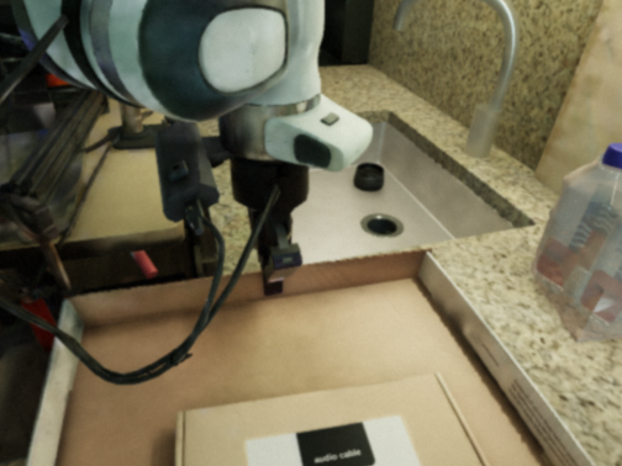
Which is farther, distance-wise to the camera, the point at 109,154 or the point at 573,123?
the point at 573,123

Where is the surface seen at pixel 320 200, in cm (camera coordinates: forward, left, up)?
(99.3, -2.0, 7.2)

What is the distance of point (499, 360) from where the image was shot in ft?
1.388

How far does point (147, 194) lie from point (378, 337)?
0.307 m

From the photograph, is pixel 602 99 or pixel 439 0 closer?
pixel 602 99

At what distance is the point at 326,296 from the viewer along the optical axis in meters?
0.517

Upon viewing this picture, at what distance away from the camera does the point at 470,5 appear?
3.094 ft

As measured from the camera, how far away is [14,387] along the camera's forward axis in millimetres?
1359

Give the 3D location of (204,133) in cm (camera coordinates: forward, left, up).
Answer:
(91.2, 21.7, 20.1)

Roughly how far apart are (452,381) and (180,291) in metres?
0.288

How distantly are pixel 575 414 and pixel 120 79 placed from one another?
1.520ft

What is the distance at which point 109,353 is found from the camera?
434 millimetres

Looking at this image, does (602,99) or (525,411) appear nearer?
(525,411)

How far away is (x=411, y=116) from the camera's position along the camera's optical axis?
41.32 inches

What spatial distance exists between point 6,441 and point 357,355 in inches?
49.67

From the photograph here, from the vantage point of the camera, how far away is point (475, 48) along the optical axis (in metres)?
0.945

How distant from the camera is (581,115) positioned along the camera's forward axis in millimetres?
708

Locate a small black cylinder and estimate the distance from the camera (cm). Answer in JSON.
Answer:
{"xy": [368, 179], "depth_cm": 101.7}
